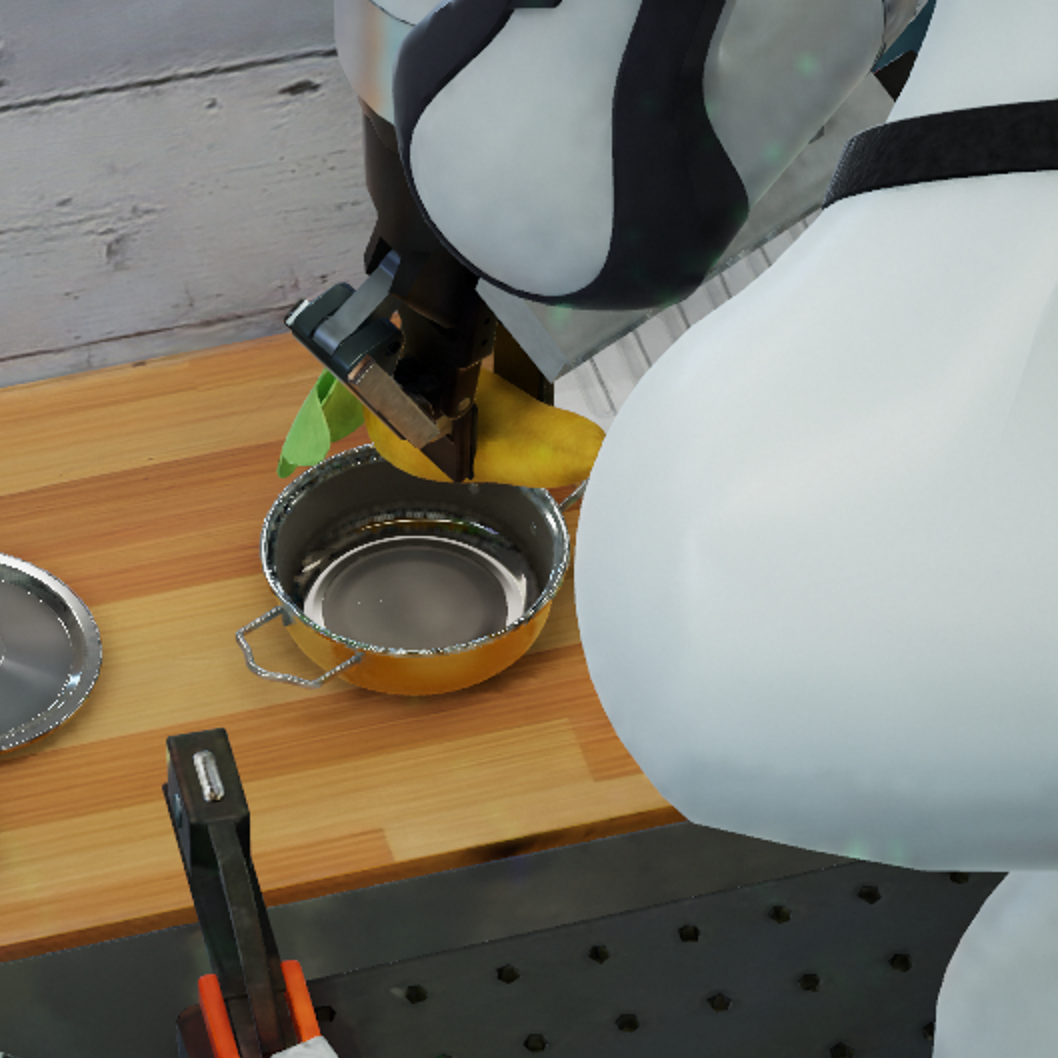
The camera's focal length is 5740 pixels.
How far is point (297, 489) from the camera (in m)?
1.860
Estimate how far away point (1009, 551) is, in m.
1.014
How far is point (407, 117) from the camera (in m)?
1.484
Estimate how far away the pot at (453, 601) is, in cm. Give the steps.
Real span ≈ 9.6 cm
Edges: (260, 554), (551, 600)
Apparent span = √((551 - 260)² + (600 - 554)²) = 295 px
Distance = focal length · real span / apparent span = 5740 · 9.6 / 295 = 186.8 cm
